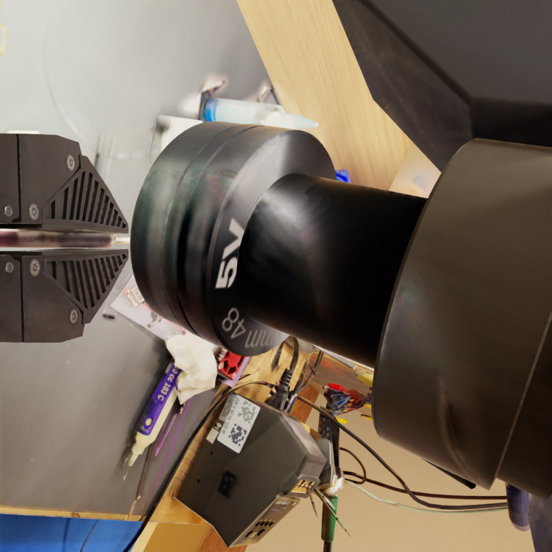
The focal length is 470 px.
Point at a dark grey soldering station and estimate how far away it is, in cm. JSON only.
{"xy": [250, 452], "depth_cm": 46.8}
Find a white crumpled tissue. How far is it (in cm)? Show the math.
Position in the image: (195, 351)
Edges: (178, 367), (215, 359)
Apparent size = √((215 - 178)² + (367 - 359)²) = 38 px
True size ≈ 3.3 cm
Distance = focal length · true size / apparent size = 470 · 3.3 / 38 = 40.8 cm
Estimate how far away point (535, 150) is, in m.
0.100
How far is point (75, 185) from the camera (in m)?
0.157
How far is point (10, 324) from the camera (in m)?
0.123
